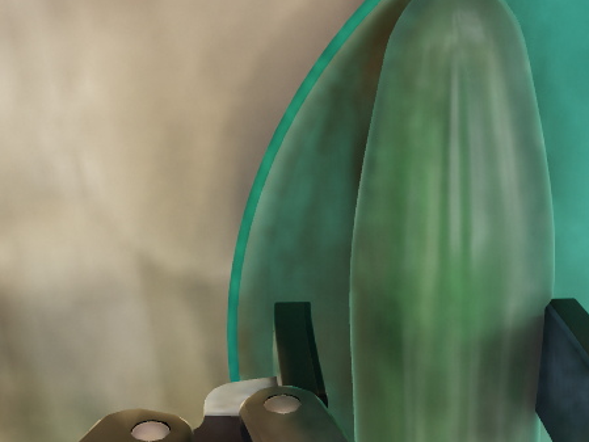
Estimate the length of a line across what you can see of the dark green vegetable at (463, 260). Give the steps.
Actual size ≈ 3.5 cm
Edges: (351, 257), (554, 263)
Apparent size = √((554 − 351)² + (263 − 257)²) = 203 px
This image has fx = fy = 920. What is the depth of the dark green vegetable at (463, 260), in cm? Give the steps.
Distance = focal length × actual size ÷ apparent size = 920 × 3.5 ÷ 203 = 15.9 cm
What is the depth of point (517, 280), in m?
0.156
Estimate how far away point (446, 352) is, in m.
0.159
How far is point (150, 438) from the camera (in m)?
0.118
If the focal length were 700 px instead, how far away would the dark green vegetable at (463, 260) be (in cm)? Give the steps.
Distance = focal length × actual size ÷ apparent size = 700 × 3.5 ÷ 203 = 12.1 cm
